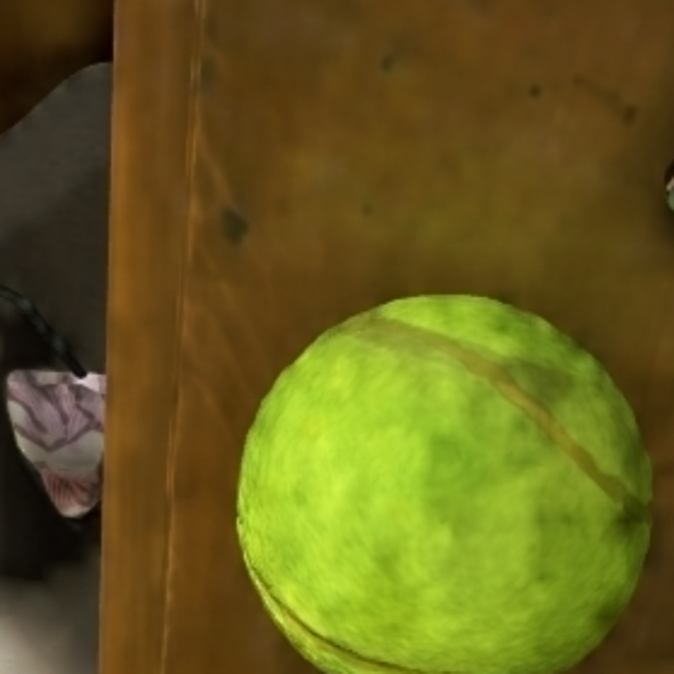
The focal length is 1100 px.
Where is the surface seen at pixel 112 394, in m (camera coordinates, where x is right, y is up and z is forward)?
(-0.041, -0.011, 0.208)

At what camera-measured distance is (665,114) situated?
16.7cm

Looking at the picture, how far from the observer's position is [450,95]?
0.170 m

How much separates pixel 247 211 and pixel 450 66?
40 mm

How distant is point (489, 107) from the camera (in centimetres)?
17.0

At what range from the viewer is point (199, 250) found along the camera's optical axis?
0.185 meters

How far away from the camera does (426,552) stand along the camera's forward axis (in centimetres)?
13.4

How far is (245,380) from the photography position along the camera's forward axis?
7.67 inches

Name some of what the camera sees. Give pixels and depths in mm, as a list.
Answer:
- green tennis ball [397,552]: 135 mm

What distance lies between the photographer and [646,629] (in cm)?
21.0

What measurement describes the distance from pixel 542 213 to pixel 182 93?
6.0cm

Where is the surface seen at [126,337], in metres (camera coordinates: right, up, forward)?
(-0.037, 0.000, 0.201)

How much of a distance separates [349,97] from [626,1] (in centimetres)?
4.3

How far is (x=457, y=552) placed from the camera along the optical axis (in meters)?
0.134
